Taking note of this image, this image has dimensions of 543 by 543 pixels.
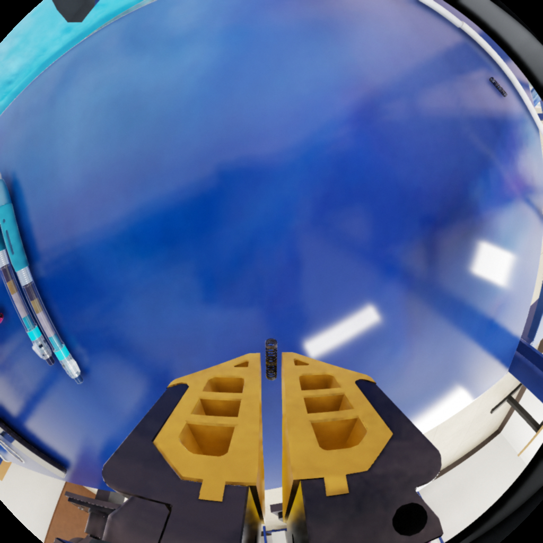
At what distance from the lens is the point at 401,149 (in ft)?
0.324

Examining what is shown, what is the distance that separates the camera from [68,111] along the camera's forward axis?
7.4 centimetres

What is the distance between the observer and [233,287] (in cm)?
11.3

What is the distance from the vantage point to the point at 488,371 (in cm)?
17.4

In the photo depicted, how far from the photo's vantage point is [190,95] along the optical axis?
0.083 metres

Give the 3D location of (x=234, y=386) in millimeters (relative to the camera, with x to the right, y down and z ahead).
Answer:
(-11, 35, 68)

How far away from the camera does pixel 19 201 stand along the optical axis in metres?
0.083

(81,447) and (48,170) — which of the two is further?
(81,447)

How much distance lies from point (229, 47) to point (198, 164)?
0.195 feet

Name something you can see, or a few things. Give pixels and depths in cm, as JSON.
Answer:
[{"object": "loose pen spring", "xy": [274, 347], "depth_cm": 8.3}, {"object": "teal pen", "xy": [8, 214], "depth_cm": 7.7}]

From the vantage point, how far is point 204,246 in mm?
106

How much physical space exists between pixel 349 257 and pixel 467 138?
110 mm

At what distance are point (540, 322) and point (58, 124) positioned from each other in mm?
489

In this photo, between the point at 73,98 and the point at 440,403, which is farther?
the point at 440,403

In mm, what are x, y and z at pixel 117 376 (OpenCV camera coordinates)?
(-99, 67, 125)

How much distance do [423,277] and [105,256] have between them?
0.172 m

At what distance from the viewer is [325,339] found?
12.8 cm

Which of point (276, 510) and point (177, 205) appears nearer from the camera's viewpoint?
point (177, 205)
